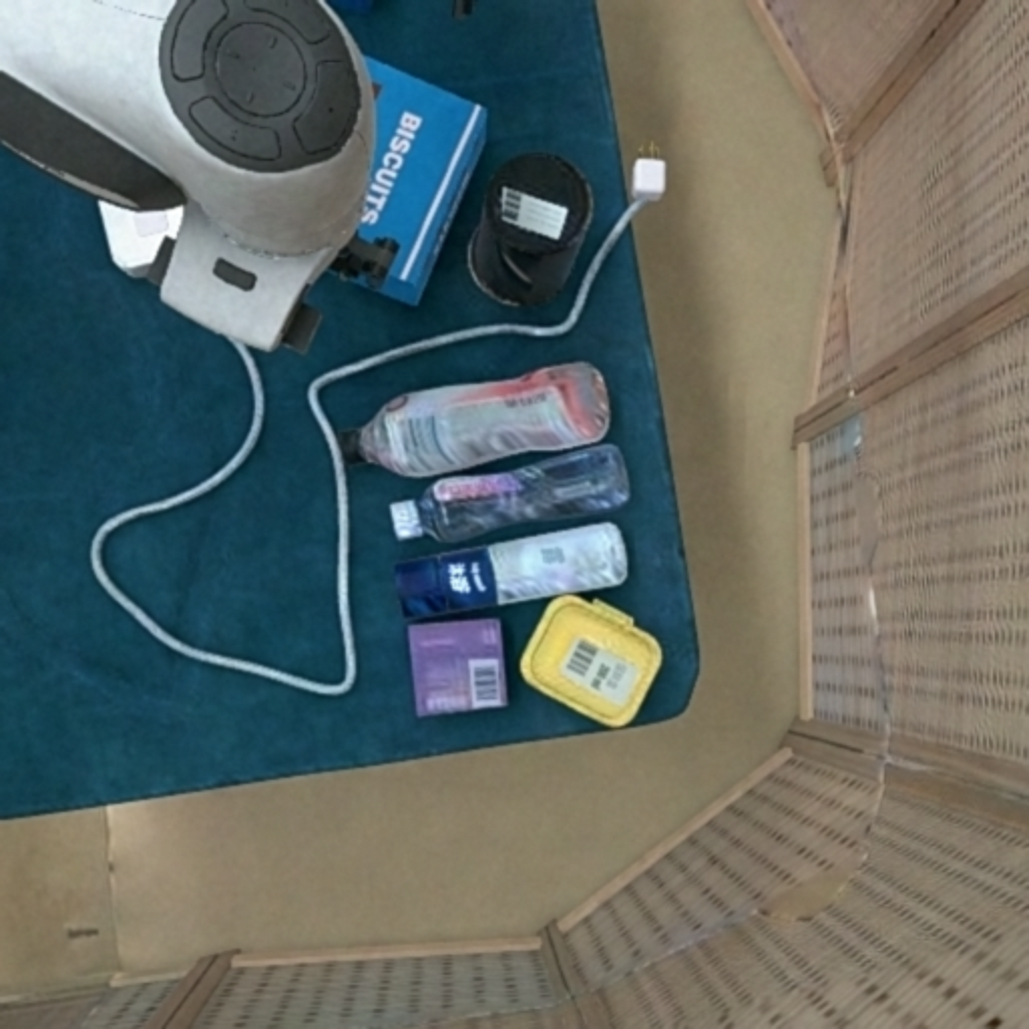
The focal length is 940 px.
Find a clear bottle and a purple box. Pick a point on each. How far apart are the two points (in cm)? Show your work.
Clear bottle: at (523, 410), depth ≈ 71.7 cm
Purple box: at (459, 682), depth ≈ 71.1 cm
Gap in the image plane ≈ 21.3 cm
Depth gap = 71.7 − 71.1 = 0.6 cm
Straight-line distance = √(gap in the image plane² + depth gap²) = √(21.3² + 0.6²) = 21.3 cm
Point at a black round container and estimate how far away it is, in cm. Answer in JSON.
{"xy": [531, 220], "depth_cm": 70.1}
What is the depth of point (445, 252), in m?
0.79
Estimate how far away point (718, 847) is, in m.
1.29
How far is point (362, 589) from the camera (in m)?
0.75
